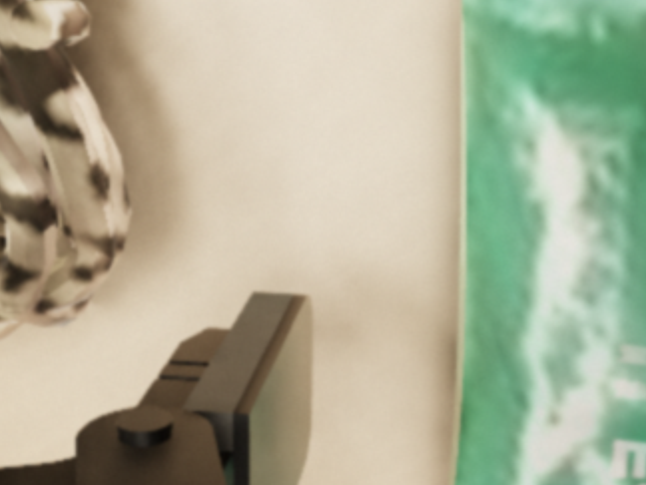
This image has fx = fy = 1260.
1. What depth does the camera see pixel (619, 230) at?
About 6.5 inches.
2. What depth does the camera see pixel (50, 194) at?
About 6.4 inches.
3. What depth does the camera see pixel (401, 118) at?
About 6.8 inches.
